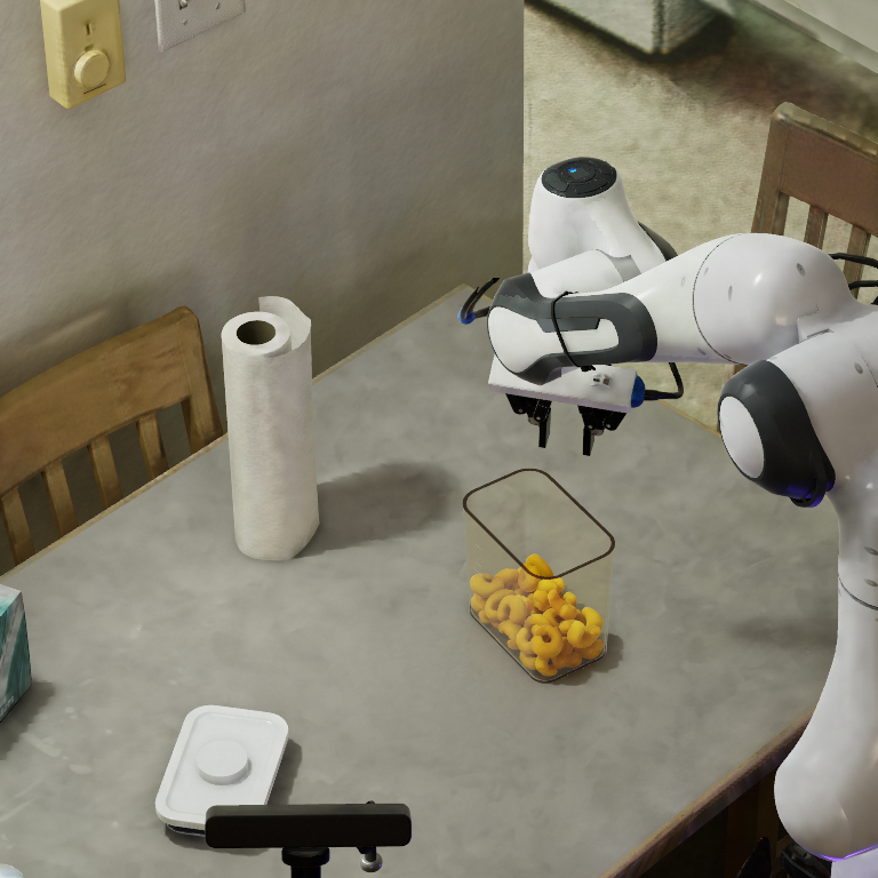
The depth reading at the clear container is 11 feet.
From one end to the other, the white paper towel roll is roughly 1 foot.
